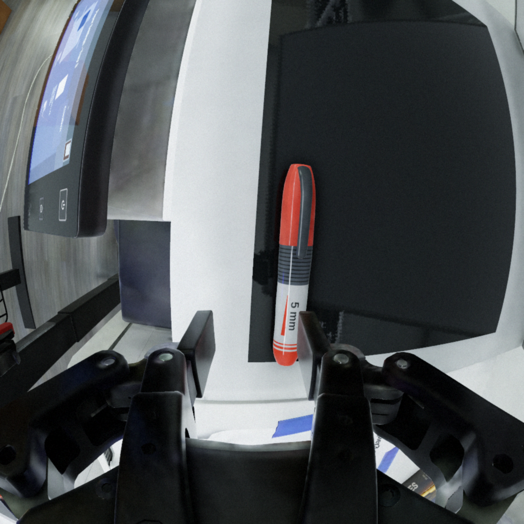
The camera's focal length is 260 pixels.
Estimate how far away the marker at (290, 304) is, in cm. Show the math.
True size: about 2.0 cm
Opposite edges: (275, 304), (306, 306)
Size in pixels = sqrt((306 - 275)^2 + (306 - 304)^2) = 31 px
Depth = focal length * true size / size in pixels = 260 * 2.0 / 31 = 16.8 cm
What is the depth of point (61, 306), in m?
1.092
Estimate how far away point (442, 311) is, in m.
0.210
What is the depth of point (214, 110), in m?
0.155
